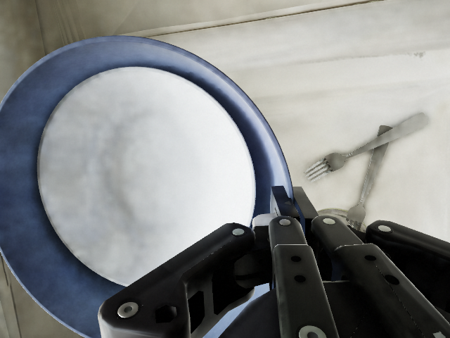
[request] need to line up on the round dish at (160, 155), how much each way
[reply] 7.4 cm left and 1.0 cm up
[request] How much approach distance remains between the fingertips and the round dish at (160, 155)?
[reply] Approx. 5.7 cm
